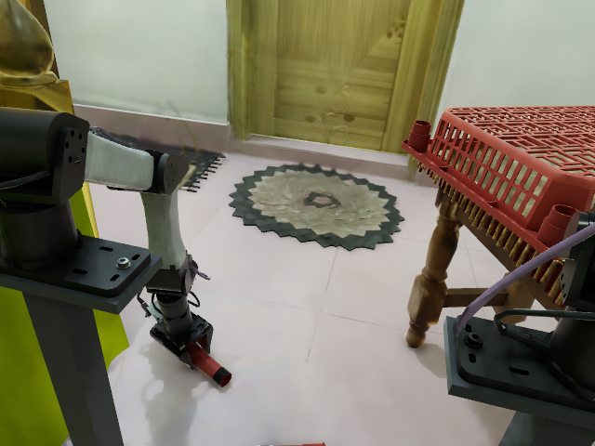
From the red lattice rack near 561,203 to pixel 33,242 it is 56.3 cm.
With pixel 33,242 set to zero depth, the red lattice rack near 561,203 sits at 11.2 cm.
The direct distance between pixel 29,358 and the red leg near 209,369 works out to 35.1 cm.
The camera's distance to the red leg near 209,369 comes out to 92.8 cm.
